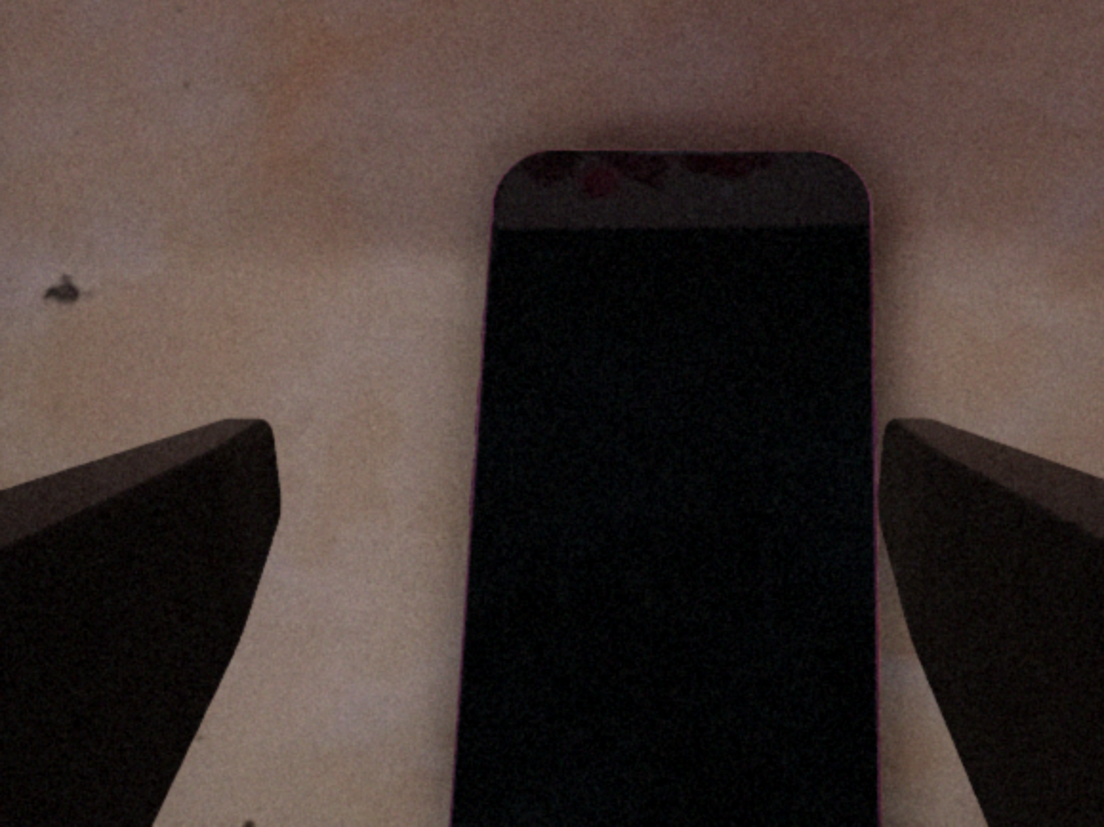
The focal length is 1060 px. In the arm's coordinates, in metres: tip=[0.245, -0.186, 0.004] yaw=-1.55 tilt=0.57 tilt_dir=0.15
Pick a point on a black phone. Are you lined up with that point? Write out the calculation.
Black phone: at (632, 340)
Where the gripper would land: (630, 532)
Gap right in the picture ≈ 0.001 m
Gap up in the picture ≈ 0.034 m
Picture right, in the arm's axes = (cos(yaw), sin(yaw)) = (cos(-1.55), sin(-1.55)) = (0.021, -1.000)
Picture up, in the arm's axes = (-sin(yaw), cos(yaw)) = (1.000, 0.021)
Move = gap right × picture right + gap up × picture up = 0.001 × (0.021, -1.000) + 0.034 × (1.000, 0.021) = (0.034, 0.000) m
Target = tip + move = (0.245, -0.186) + (0.034, 0.000) = (0.279, -0.186) m
Length of the move = √(0.034² + 0.000²) = 0.034 m
Lined up (within 0.02 m)? 0.034 ≥ 0.02, so no
